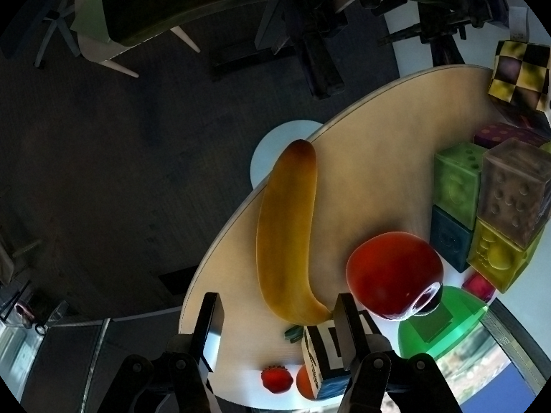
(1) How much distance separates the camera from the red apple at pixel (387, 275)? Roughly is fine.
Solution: In camera coordinates, the red apple at pixel (387, 275) has a depth of 0.14 metres.
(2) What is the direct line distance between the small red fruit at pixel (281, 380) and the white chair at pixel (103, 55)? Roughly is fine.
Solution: In the real scene, the small red fruit at pixel (281, 380) and the white chair at pixel (103, 55) are separated by 1.03 metres, point to point.
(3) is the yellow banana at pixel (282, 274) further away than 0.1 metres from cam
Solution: Yes
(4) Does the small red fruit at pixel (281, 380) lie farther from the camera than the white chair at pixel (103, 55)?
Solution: No
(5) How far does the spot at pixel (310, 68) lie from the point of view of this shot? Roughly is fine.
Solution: Seen from the camera, the spot at pixel (310, 68) lies at a depth of 0.22 metres.
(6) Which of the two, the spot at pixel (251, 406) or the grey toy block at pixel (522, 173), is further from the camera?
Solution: Checking the spot at pixel (251, 406) against the grey toy block at pixel (522, 173), the farther from the camera turns out to be the spot at pixel (251, 406).
